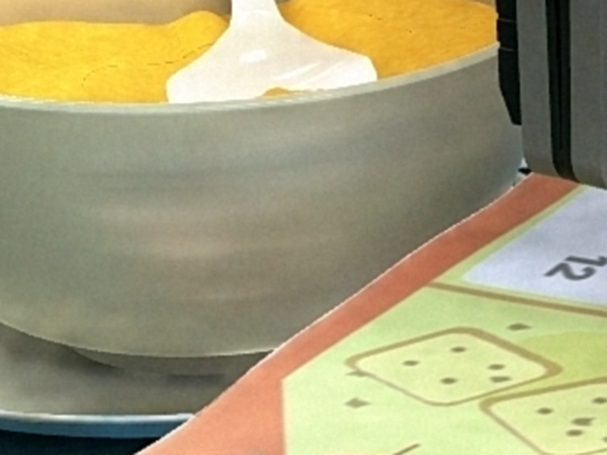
Q1. Distance, the white spoon @ x=272, y=42 to the spot at pixel x=87, y=316, in m?
A1. About 0.069 meters

Q2. If you stretched a string from the spot at pixel x=377, y=220 straight to the spot at pixel x=75, y=96, how long would it be, in m?
A2. About 0.064 meters

Q3. please estimate depth for the white spoon @ x=272, y=42
(in m)
A3. About 0.745 meters

